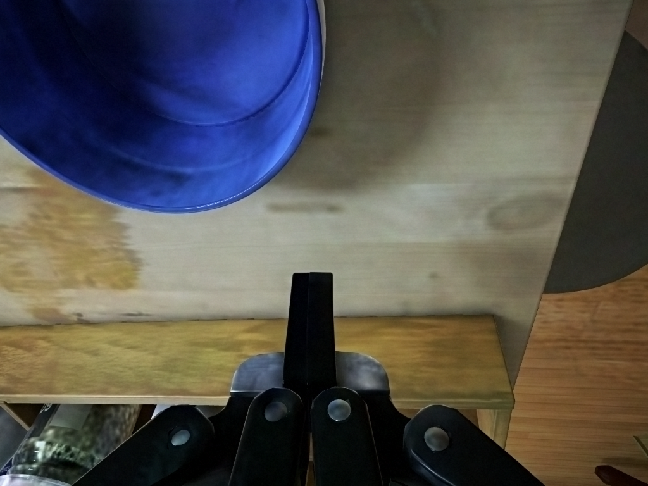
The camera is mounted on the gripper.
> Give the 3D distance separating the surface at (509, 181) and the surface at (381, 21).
83 millimetres
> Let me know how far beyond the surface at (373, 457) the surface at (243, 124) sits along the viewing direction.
95 millimetres
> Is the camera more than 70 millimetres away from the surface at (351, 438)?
Yes
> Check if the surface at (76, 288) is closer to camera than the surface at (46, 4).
No
